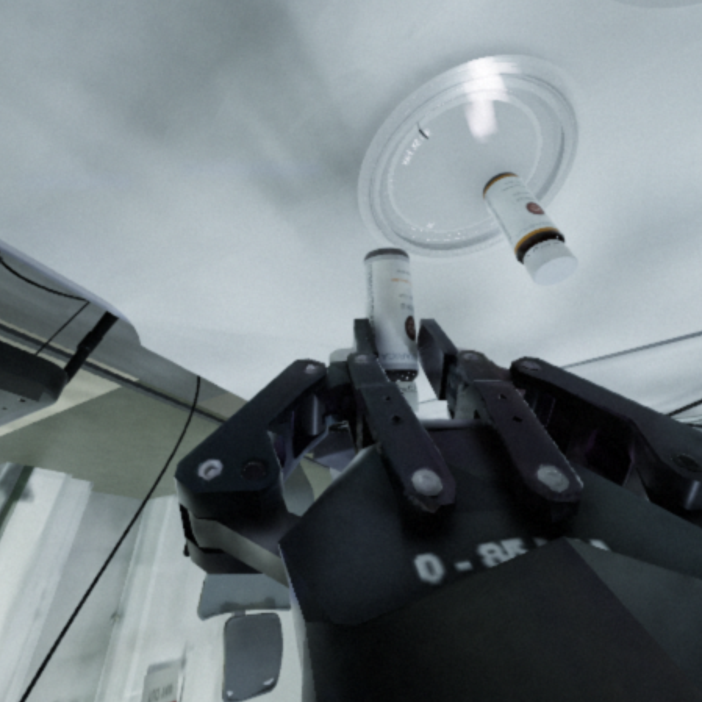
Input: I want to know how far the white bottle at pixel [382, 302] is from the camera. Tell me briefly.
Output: Looks like 6.4 in.
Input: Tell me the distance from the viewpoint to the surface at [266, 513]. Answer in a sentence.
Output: Its depth is about 3.2 in.
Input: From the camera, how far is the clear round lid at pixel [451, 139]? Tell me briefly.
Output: 7.3 in, roughly.
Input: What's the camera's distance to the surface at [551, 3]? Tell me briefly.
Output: About 5.4 in.
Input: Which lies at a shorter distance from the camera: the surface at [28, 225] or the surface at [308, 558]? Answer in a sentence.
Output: That's the surface at [308, 558].
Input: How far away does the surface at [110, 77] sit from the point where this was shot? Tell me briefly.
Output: Roughly 5.6 in.
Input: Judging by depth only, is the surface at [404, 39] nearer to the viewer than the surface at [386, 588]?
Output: No.
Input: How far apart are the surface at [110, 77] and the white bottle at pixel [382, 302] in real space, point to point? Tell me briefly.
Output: approx 6.9 in
